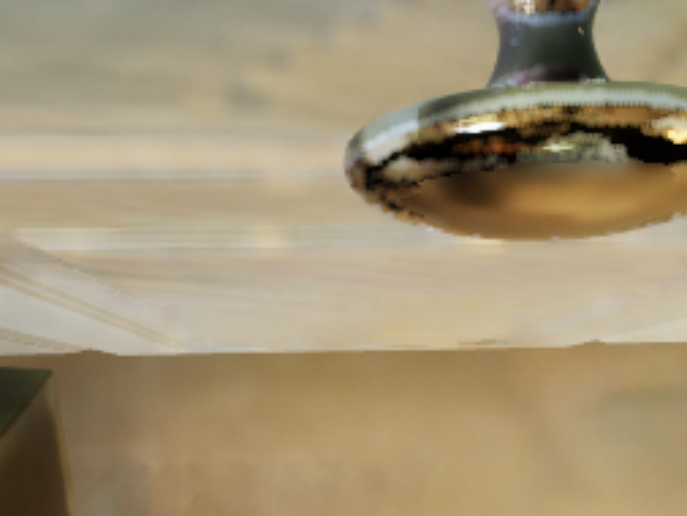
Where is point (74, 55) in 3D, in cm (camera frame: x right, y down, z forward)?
(-2.7, -2.0, 11.1)

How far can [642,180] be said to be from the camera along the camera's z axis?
2.71 inches

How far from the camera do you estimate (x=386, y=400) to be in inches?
33.52

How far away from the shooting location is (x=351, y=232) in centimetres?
24.4

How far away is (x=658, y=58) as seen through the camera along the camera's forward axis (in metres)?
0.113

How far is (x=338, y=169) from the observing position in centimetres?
17.2

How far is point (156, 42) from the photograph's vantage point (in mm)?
107

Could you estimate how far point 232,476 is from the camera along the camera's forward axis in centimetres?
84.2

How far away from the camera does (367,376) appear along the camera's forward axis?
2.801ft

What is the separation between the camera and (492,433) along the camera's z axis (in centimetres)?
85.0

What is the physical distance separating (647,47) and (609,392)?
30.70 inches

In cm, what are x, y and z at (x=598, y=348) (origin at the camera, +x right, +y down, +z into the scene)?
(20.8, 7.4, 86.0)

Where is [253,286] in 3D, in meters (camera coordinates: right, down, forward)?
(-0.027, 0.009, 0.330)
